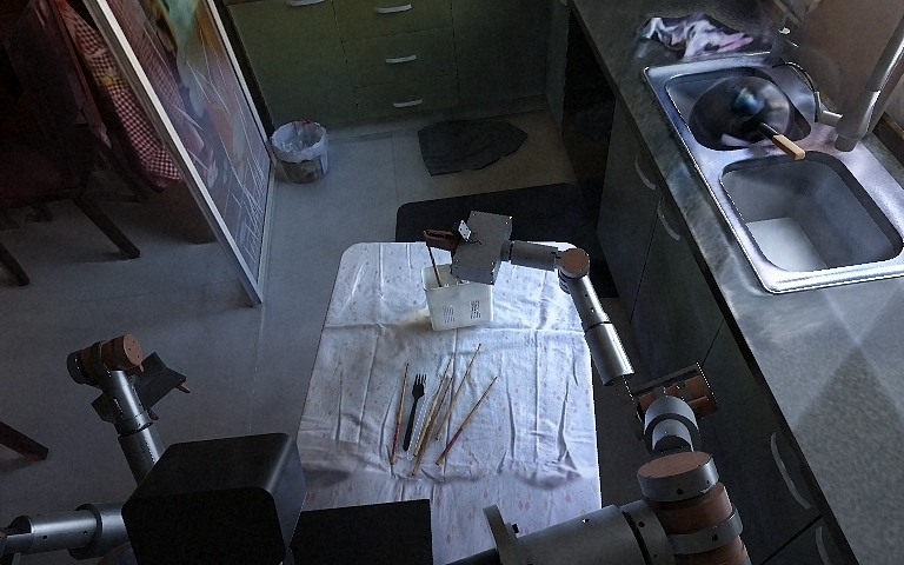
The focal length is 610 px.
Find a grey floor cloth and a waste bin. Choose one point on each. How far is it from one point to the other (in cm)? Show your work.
Grey floor cloth: pixel (447, 144), depth: about 297.7 cm
Waste bin: pixel (290, 145), depth: about 291.0 cm
Difference in the image plane: about 75.7 cm
Depth difference = 297.7 - 291.0 = 6.7 cm
Straight-line distance = sqrt(difference in the image plane^2 + depth difference^2) = sqrt(75.7^2 + 6.7^2) = 76.0 cm
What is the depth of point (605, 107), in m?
2.014
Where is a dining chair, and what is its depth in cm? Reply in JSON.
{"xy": [59, 74], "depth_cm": 224.1}
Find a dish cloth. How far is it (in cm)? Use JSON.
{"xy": [692, 31], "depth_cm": 191.4}
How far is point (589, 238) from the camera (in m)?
2.526
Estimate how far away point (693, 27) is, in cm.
192.6
